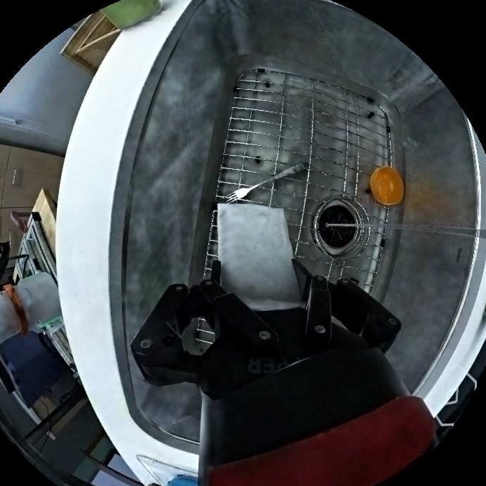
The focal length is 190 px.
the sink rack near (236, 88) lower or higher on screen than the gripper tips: higher
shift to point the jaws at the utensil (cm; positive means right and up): 12, 11
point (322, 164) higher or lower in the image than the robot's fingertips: higher
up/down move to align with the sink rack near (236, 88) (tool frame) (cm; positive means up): 28
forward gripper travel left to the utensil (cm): 18
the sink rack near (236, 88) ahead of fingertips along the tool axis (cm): 24
